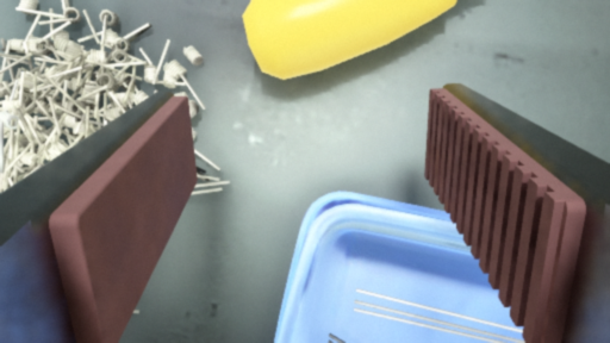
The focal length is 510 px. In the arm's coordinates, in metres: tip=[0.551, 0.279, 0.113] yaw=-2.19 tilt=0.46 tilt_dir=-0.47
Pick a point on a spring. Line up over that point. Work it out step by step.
Spring: pixel (201, 185)
Going straight down, the gripper lands at: (318, 154)
Gap right in the picture: about -0.034 m
Gap up in the picture: about -0.009 m
Picture right, in the arm's axes = (cos(yaw), sin(yaw)) = (cos(-2.19), sin(-2.19)) = (-0.580, -0.814)
Picture up, in the arm's axes = (-sin(yaw), cos(yaw)) = (0.814, -0.580)
Move = gap right * picture right + gap up * picture up = -0.034 * (-0.580, -0.814) + (-0.009) * (0.814, -0.580) = (0.012, 0.033) m
Goal = tip + move = (0.551, 0.279) + (0.012, 0.033) = (0.563, 0.312) m
Length of the move = sqrt(0.012^2 + 0.033^2) = 0.035 m
Already lined up (within 0.02 m)? 0.035 >= 0.02, so no
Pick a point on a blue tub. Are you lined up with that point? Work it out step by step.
Blue tub: pixel (355, 248)
Going straight down, the gripper lands at: (318, 154)
Gap right in the picture: about 0.010 m
Gap up in the picture: about -0.027 m
Picture right, in the arm's axes = (cos(yaw), sin(yaw)) = (cos(-2.19), sin(-2.19)) = (-0.580, -0.814)
Picture up, in the arm's axes = (-sin(yaw), cos(yaw)) = (0.814, -0.580)
Move = gap right * picture right + gap up * picture up = 0.010 * (-0.580, -0.814) + (-0.027) * (0.814, -0.580) = (-0.028, 0.008) m
Goal = tip + move = (0.551, 0.279) + (-0.028, 0.008) = (0.523, 0.287) m
Length of the move = sqrt((-0.028)^2 + 0.008^2) = 0.029 m
Lined up (within 0.02 m)? 0.029 >= 0.02, so no
